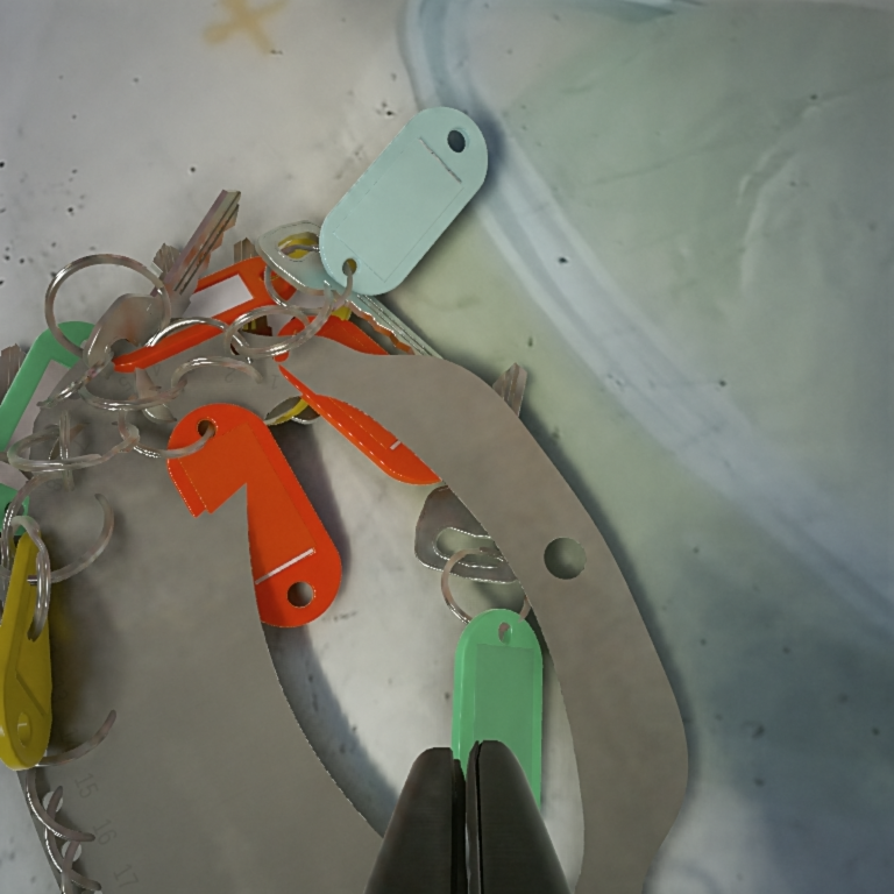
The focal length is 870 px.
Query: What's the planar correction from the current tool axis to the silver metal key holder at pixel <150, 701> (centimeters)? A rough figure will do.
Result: Left 6 cm / down 4 cm.
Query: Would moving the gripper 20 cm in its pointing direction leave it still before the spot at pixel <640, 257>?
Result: No.
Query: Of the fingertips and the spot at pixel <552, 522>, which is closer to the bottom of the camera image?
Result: The fingertips.
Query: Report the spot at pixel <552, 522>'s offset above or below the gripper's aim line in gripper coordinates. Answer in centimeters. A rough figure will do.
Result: Down 2 cm.
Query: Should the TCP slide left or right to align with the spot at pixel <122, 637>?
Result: Left.
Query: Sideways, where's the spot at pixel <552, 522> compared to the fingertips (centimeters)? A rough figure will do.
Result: Right 2 cm.
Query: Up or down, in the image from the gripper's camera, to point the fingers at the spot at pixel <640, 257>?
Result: Up.
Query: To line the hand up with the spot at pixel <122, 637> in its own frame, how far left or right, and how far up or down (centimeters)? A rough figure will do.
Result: Left 7 cm / down 3 cm.
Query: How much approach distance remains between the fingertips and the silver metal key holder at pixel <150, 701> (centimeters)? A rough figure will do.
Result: About 5 cm.
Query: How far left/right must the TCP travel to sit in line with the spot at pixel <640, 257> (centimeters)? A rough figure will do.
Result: Right 4 cm.
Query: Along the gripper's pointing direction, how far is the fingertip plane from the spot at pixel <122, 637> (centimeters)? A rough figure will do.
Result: About 6 cm.
